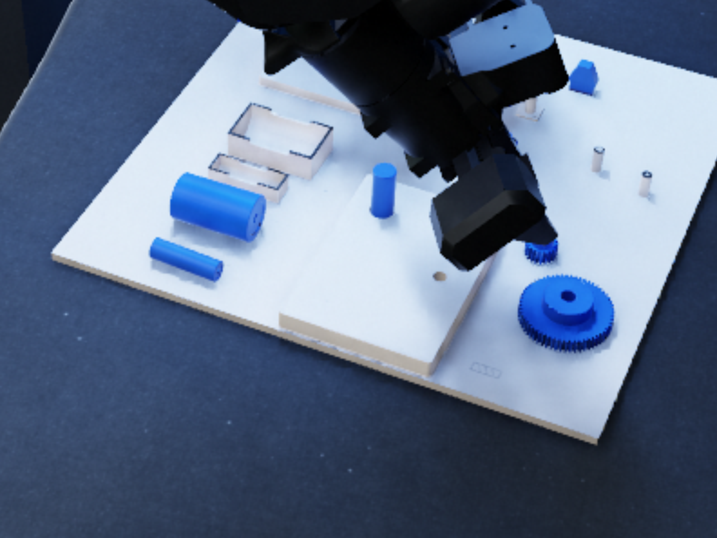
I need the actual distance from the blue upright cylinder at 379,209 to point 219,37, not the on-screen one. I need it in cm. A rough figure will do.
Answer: 26 centimeters
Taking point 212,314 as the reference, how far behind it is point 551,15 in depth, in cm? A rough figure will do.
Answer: 25 centimeters
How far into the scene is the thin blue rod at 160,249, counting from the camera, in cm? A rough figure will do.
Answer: 116 centimeters
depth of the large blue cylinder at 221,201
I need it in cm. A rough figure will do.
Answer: 116 centimeters
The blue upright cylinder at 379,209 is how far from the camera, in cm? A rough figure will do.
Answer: 118 centimeters
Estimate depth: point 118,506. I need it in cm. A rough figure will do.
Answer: 103 centimeters
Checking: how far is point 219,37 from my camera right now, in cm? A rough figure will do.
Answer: 136 centimeters
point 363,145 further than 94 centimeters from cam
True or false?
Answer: true
